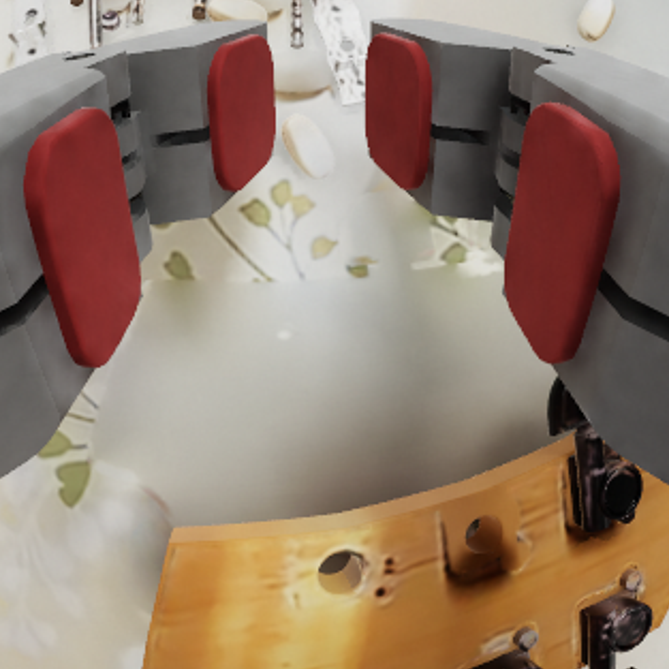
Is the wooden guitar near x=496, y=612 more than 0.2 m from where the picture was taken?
no
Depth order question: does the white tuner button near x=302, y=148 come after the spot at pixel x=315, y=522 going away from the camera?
yes
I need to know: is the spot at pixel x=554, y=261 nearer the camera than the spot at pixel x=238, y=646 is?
yes
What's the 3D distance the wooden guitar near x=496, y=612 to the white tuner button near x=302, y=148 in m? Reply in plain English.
Estimated: 0.138 m.
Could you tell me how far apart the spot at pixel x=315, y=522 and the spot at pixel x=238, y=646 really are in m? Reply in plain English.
It comes to 0.035 m.
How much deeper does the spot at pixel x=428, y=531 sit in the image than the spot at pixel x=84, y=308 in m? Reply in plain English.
0.064 m.
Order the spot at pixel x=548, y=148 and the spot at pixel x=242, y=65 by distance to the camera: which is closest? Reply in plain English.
The closer one is the spot at pixel x=548, y=148.
